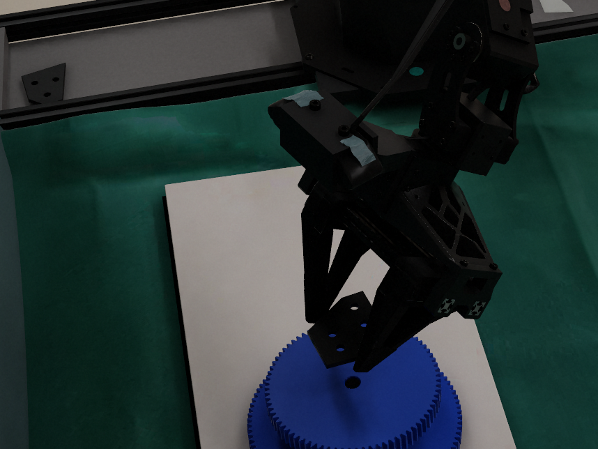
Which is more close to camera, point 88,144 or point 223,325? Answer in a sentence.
It looks like point 223,325 is nearer.
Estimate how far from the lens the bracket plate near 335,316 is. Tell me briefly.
Looks like 3.4 feet.
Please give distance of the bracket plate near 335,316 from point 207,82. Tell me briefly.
Somewhere around 1.4 feet.
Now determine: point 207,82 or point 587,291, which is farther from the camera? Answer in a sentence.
It's point 207,82.
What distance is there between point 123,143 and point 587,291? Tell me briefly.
Somewhere around 1.4 feet.
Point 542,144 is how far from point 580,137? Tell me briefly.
Approximately 0.1 feet.
